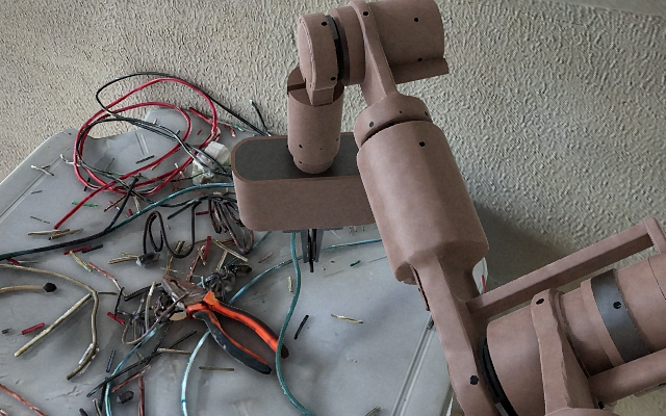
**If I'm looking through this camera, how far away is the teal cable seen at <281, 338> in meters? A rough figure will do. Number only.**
0.88

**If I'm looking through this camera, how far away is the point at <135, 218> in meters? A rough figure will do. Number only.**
1.03

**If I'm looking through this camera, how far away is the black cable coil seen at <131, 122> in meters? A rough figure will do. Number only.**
1.12

